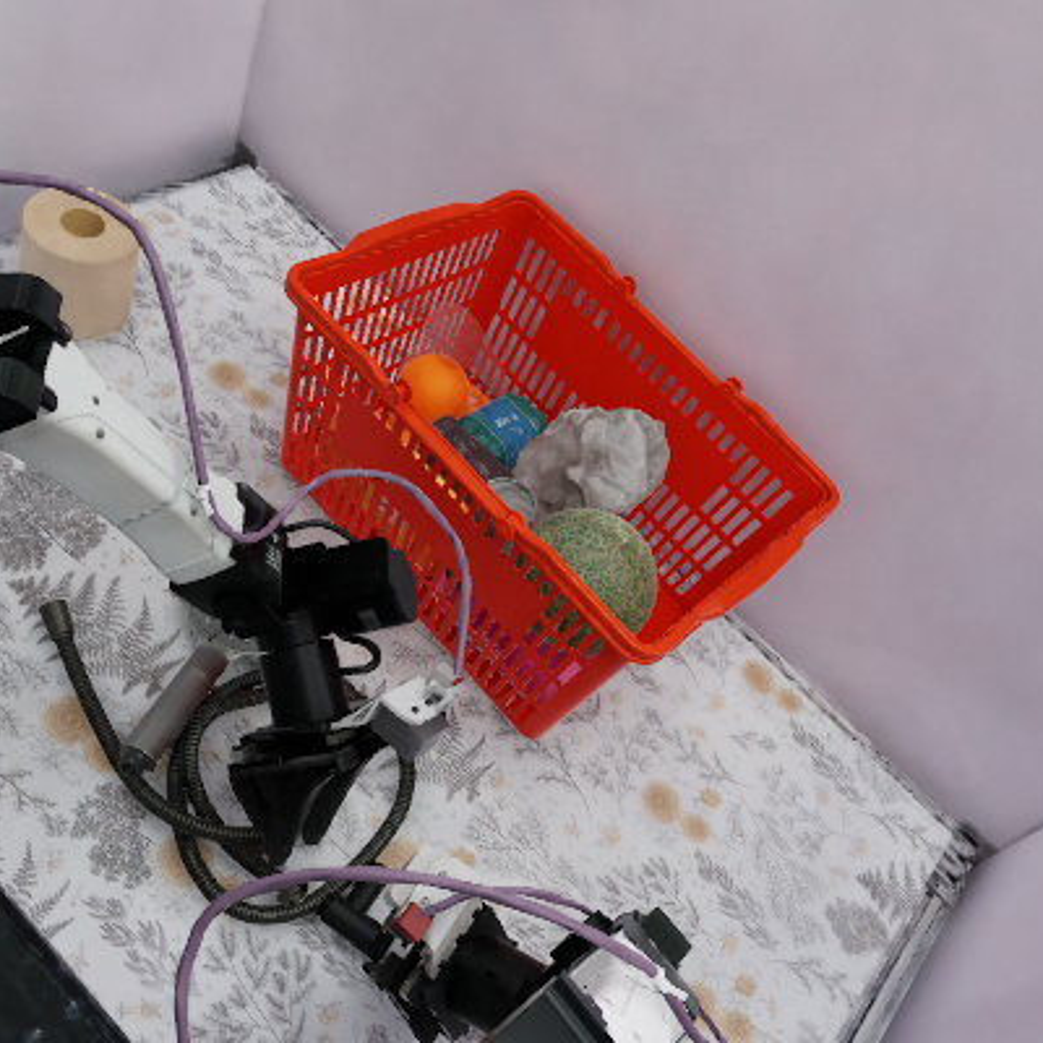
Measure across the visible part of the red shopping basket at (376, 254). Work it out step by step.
True span ≈ 45.2 cm
Edges: (350, 242), (695, 630)
Span in the image = √((695 − 350)² + (630 − 242)²) = 519 px
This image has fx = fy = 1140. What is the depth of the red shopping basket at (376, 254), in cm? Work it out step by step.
Depth = focal length × true span / span in the image = 1140 × 45.2 / 519 = 99.3 cm
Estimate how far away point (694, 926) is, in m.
1.016
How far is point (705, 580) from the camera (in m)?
1.183
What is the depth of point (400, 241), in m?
1.040
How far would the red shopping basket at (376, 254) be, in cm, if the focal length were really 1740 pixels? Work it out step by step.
Depth = focal length × true span / span in the image = 1740 × 45.2 / 519 = 151.5 cm
